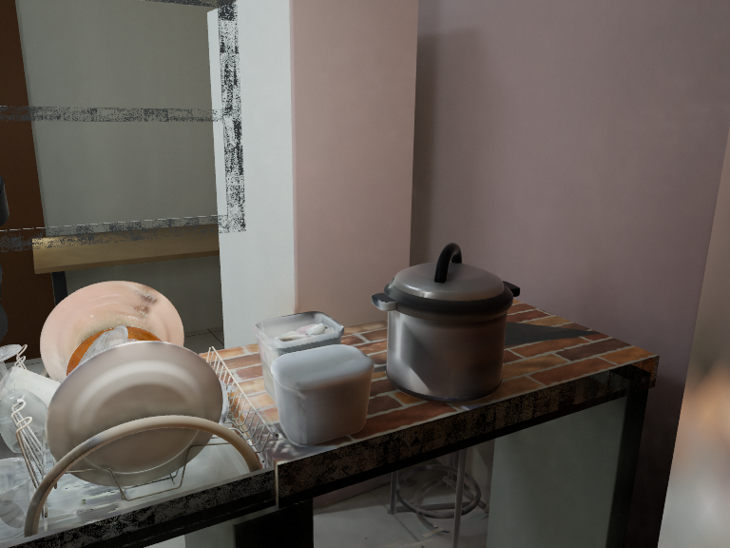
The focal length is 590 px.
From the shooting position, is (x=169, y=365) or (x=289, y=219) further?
(x=289, y=219)

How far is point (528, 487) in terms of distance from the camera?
1.711 metres

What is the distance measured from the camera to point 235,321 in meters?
2.494

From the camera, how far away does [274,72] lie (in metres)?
1.860

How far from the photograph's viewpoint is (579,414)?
150.8 cm

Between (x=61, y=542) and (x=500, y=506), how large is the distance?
136.5 cm

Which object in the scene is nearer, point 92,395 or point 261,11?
point 92,395

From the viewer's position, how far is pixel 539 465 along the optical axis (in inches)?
65.29

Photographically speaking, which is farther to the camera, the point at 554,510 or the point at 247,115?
the point at 247,115

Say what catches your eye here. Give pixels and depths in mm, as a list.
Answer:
- wire dish rack (41, 501): 808 mm
- white plastic storage tub (339, 406): 996 mm
- cooking pot (455, 321): 1089 mm

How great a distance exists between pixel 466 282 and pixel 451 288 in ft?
0.122

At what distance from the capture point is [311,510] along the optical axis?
0.997 meters

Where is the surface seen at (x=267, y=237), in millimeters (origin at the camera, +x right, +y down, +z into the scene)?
(-344, -129, 2079)

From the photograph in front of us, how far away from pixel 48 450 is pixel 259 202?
3.911 feet

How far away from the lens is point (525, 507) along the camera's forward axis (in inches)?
68.18

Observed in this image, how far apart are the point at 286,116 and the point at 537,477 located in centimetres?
130.0

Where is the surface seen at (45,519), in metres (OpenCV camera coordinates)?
(-0.462, 0.355, 0.851)

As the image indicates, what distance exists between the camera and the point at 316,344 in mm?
1101
